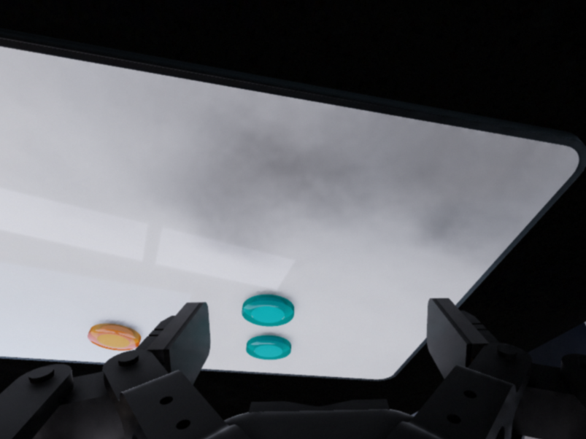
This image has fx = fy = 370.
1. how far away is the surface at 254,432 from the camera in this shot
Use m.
From where the picture was taken, the surface at 254,432 is about 0.075 metres away.
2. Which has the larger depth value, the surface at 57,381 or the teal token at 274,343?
When the surface at 57,381 and the teal token at 274,343 are compared by camera distance, the farther is the teal token at 274,343.
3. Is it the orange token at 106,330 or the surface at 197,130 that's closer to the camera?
Of the two, the orange token at 106,330 and the surface at 197,130, the one nearest the camera is the surface at 197,130.
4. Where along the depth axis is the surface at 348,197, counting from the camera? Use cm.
The estimated depth of the surface at 348,197 from the camera is 14.7 centimetres.
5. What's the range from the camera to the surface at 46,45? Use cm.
The camera is separated from the surface at 46,45 by 10.9 centimetres.
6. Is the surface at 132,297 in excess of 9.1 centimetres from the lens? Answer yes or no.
Yes
